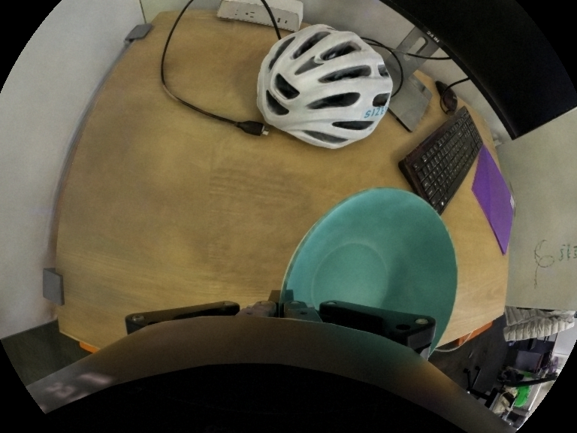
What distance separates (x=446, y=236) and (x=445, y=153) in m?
0.332

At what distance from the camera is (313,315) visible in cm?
7.6

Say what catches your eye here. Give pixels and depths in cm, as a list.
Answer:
- purple folder (491, 206): 43.5 cm
- black cable (254, 127): 29.3 cm
- black keyboard (438, 162): 36.4 cm
- white bike helmet (313, 84): 21.7 cm

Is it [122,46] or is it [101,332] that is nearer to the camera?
[101,332]

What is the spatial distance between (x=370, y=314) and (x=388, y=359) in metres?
0.076

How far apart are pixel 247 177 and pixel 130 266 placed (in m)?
0.210

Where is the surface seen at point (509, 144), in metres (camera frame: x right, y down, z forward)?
(0.956, -0.311, 0.547)

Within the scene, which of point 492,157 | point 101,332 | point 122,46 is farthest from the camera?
point 492,157

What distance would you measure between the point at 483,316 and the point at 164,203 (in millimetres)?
785

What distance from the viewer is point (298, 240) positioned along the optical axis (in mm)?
297

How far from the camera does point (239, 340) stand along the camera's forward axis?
18mm

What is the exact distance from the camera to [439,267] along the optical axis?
17.4 cm

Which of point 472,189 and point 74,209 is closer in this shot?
point 74,209

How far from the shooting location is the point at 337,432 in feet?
0.127

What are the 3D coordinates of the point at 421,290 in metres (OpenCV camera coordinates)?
(0.140, 0.078, 0.190)

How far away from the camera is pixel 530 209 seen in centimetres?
46.0

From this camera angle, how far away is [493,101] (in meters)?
0.232

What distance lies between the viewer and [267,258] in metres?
0.283
